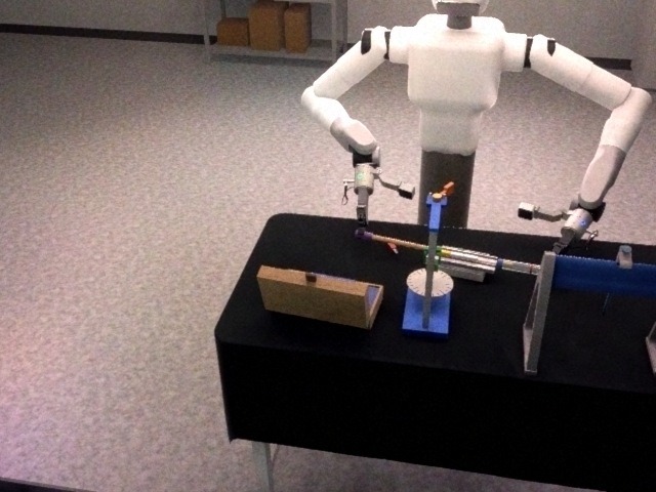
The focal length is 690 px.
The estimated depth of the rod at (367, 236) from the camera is 1.9 metres.
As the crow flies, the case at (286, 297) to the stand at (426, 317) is 0.3 metres.
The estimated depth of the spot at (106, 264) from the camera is 3.2 metres.
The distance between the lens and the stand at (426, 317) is 1.6 metres.
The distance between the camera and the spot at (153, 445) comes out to 2.3 metres.
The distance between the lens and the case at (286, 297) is 1.6 metres.
